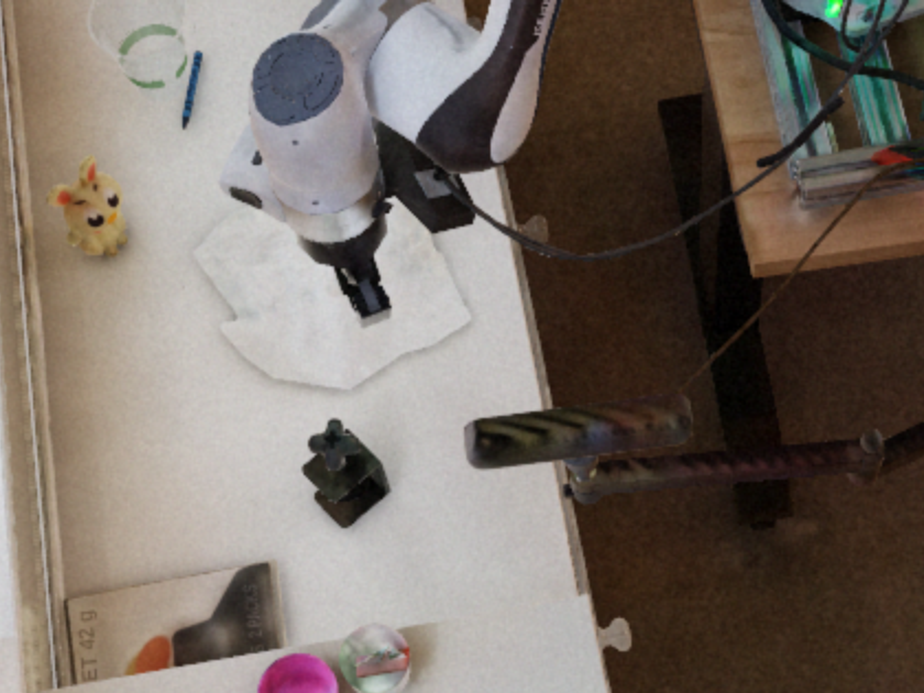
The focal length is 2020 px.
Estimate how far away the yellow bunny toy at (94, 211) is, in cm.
196.5
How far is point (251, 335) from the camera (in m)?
1.851
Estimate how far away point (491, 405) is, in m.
1.803
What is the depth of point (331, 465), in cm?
166.8
